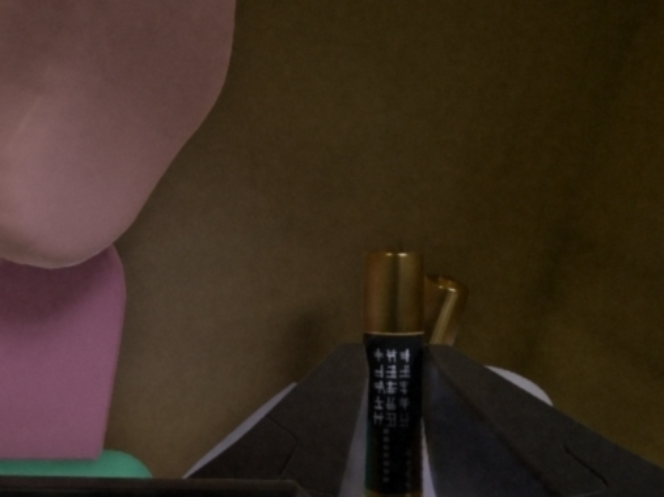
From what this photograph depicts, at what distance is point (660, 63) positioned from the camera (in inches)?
5.26

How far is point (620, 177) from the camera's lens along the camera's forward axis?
14.0 centimetres

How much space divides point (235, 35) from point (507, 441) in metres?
0.082

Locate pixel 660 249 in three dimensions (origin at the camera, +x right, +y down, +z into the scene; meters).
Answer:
(0.064, 0.000, 0.128)

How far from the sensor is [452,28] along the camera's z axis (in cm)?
12.8

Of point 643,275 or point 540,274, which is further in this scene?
point 540,274

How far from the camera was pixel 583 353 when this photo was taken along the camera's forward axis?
14.4 centimetres

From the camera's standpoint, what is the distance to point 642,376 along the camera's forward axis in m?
0.129

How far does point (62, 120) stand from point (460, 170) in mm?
84

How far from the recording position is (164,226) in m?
0.122

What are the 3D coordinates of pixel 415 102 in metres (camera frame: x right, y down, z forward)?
(0.017, -0.029, 0.130)

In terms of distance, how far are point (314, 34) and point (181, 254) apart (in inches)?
1.91

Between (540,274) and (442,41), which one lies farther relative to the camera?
(540,274)

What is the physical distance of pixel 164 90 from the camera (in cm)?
9.2

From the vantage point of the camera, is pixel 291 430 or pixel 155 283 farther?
pixel 155 283

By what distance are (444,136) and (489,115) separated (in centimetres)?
1.1

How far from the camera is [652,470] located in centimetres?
6.3
